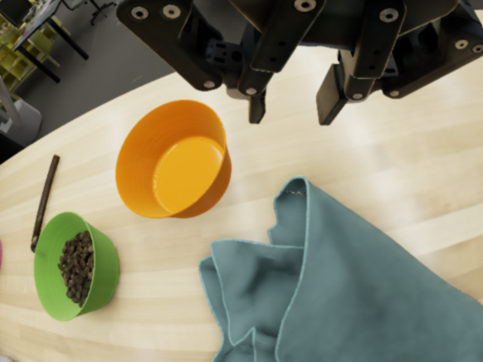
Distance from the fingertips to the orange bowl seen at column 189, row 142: 15.6 centimeters.
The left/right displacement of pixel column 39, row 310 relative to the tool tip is 32.0 centimeters to the left.
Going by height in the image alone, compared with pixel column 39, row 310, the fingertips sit higher.
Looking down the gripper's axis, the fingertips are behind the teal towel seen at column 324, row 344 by 1.5 centimeters.
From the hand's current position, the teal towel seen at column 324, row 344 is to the right.
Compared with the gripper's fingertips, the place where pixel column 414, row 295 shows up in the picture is lower.
